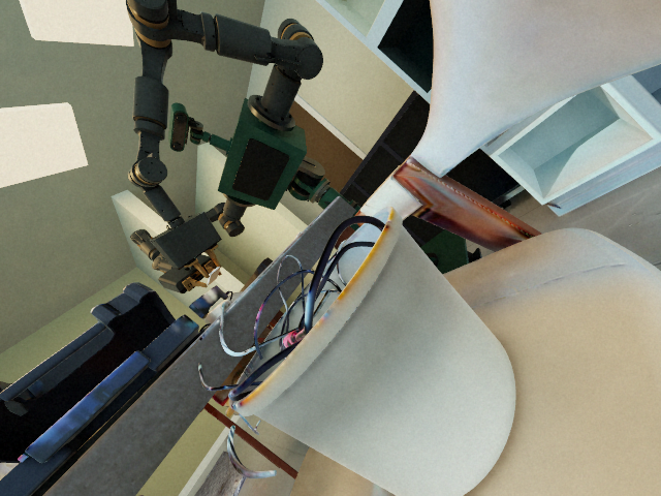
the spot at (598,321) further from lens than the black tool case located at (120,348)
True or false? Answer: False.
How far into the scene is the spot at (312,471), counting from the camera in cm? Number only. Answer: 37.8
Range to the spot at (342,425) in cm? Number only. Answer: 17.4
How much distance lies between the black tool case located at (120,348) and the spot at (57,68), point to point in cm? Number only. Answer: 206.1
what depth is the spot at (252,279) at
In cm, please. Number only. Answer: 94.5
